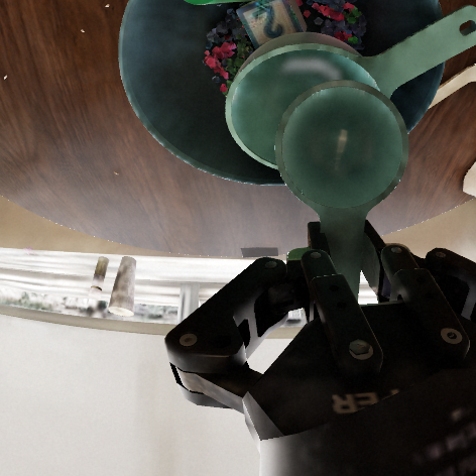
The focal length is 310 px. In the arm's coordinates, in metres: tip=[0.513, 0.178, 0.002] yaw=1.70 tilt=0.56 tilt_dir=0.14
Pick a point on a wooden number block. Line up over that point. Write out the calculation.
Wooden number block: pixel (278, 15)
Going straight down, the gripper lands at: (323, 160)
Gap right in the picture ≈ -0.025 m
Gap up in the picture ≈ 0.092 m
Picture right, in the arm's axes = (cos(yaw), sin(yaw)) = (cos(1.70), sin(1.70)) = (-0.129, 0.992)
Picture up, in the arm's axes = (-sin(yaw), cos(yaw)) = (-0.992, -0.129)
Move = gap right × picture right + gap up × picture up = -0.025 × (-0.129, 0.992) + 0.092 × (-0.992, -0.129) = (-0.088, -0.037) m
New position = tip + move = (0.513, 0.178) + (-0.088, -0.037) = (0.425, 0.141) m
Length of the move = √((-0.088)² + (-0.037)²) = 0.095 m
Lined up before the move (within 0.02 m)? 0.095 ≥ 0.02, so no
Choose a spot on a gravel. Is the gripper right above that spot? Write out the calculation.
Gravel: pixel (335, 11)
Going straight down, the gripper lands at: (323, 160)
Gap right in the picture ≈ 0.011 m
Gap up in the picture ≈ 0.085 m
Picture right, in the arm's axes = (cos(yaw), sin(yaw)) = (cos(1.70), sin(1.70)) = (-0.129, 0.992)
Picture up, in the arm's axes = (-sin(yaw), cos(yaw)) = (-0.992, -0.129)
Move = gap right × picture right + gap up × picture up = 0.011 × (-0.129, 0.992) + 0.085 × (-0.992, -0.129) = (-0.086, 0.000) m
New position = tip + move = (0.513, 0.178) + (-0.086, 0.000) = (0.427, 0.178) m
Length of the move = √((-0.086)² + 0.000²) = 0.086 m
Lined up (within 0.02 m)? 0.086 ≥ 0.02, so no
